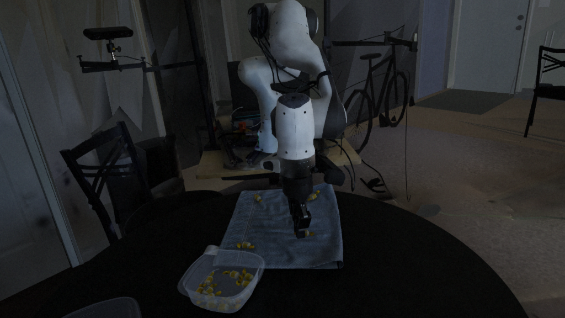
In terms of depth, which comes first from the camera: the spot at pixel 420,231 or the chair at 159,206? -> spot at pixel 420,231
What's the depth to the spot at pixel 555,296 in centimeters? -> 166
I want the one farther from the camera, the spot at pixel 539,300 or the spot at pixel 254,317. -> spot at pixel 539,300
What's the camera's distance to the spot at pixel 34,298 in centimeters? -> 193
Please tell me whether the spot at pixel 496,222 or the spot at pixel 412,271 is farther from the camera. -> spot at pixel 496,222
